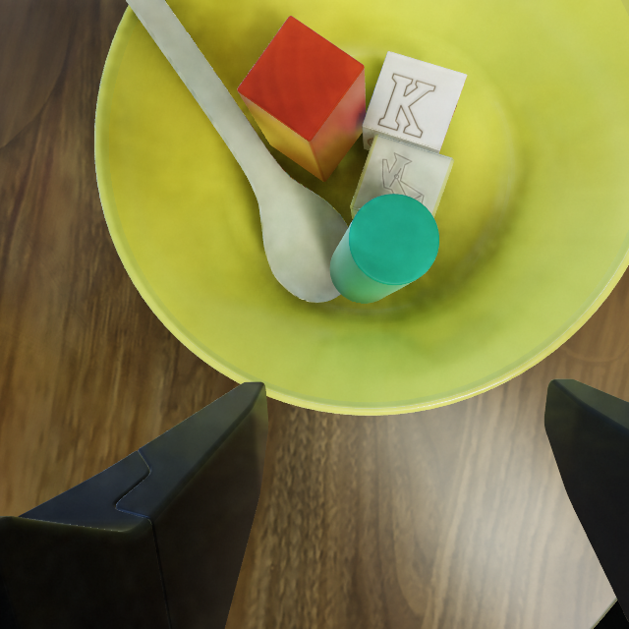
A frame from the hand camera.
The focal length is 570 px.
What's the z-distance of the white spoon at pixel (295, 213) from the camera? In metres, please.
0.225 m from the camera.

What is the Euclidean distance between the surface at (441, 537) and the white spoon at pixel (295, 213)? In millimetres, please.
~145 mm

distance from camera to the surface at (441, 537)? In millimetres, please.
That's 237 mm.

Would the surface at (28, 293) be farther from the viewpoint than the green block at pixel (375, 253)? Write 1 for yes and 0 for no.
1

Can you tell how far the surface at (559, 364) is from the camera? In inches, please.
I'd say 9.1 in.

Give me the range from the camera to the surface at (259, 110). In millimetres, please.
187 mm from the camera.

